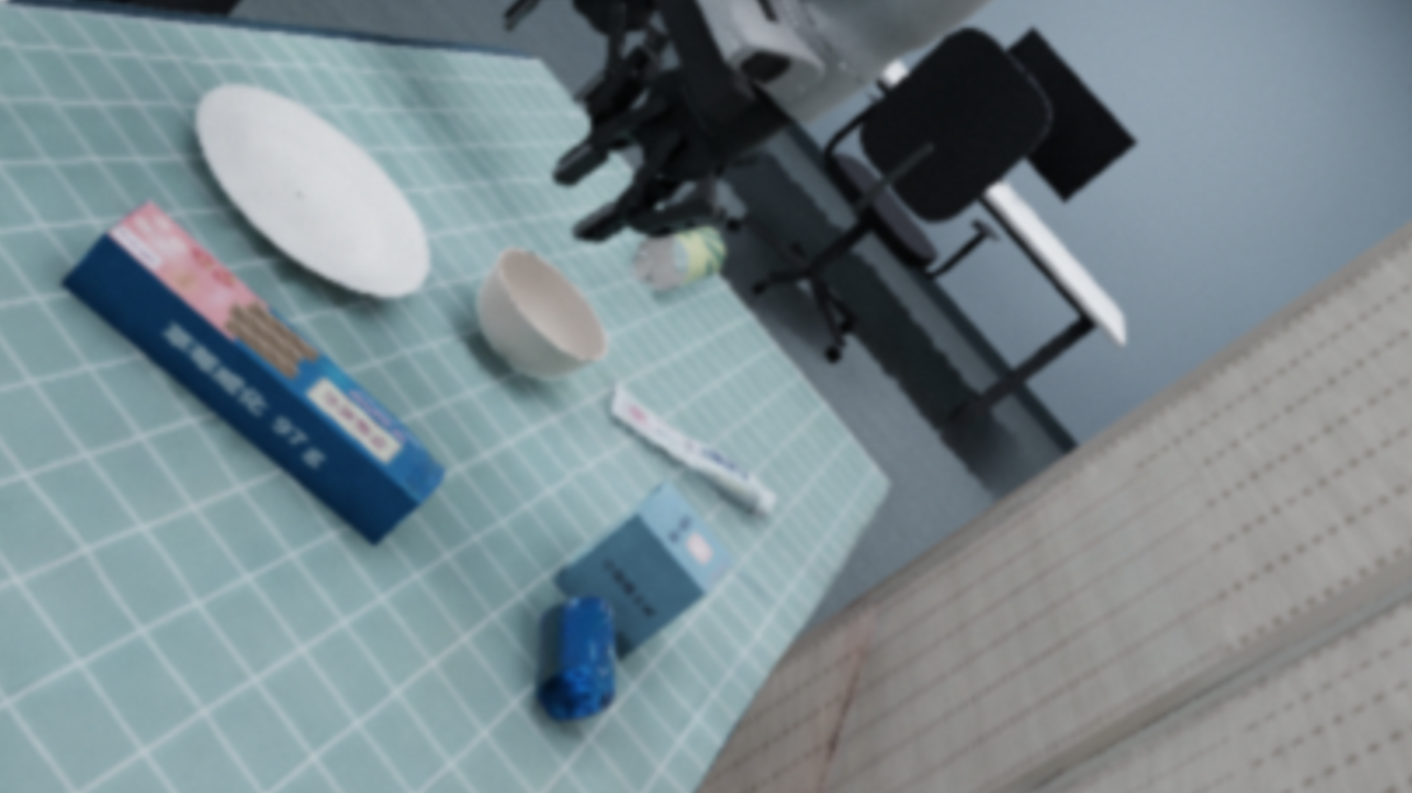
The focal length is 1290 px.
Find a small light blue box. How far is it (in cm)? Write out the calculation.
Position in the image: (658, 532)
Edge pixels: (608, 525), (679, 614)
Span in pixels = √((679 − 608)² + (614 − 525)²) = 114 px
Real span ≈ 7.5 cm
Distance from the camera = focal length × real span ÷ span in pixels = 1290 × 7.5 ÷ 114 = 84.9 cm
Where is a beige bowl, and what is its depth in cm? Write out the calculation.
Position in the image: (550, 347)
Edge pixels: (488, 272), (583, 368)
Span in pixels = √((583 − 488)² + (368 − 272)²) = 135 px
Real span ≈ 10.5 cm
Distance from the camera = focal length × real span ÷ span in pixels = 1290 × 10.5 ÷ 135 = 100.3 cm
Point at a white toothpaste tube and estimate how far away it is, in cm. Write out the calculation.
Position in the image: (742, 483)
Edge pixels: (611, 392), (759, 502)
Span in pixels = √((759 − 611)² + (502 − 392)²) = 184 px
Real span ≈ 16.9 cm
Distance from the camera = focal length × real span ÷ span in pixels = 1290 × 16.9 ÷ 184 = 118.5 cm
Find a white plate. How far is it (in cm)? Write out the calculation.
Position in the image: (358, 218)
Edge pixels: (211, 91), (411, 291)
Span in pixels = √((411 − 211)² + (291 − 91)²) = 283 px
Real span ≈ 20.5 cm
Distance from the camera = focal length × real span ÷ span in pixels = 1290 × 20.5 ÷ 283 = 93.4 cm
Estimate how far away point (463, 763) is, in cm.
69.9
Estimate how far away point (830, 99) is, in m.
0.789
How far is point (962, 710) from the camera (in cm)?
141.2
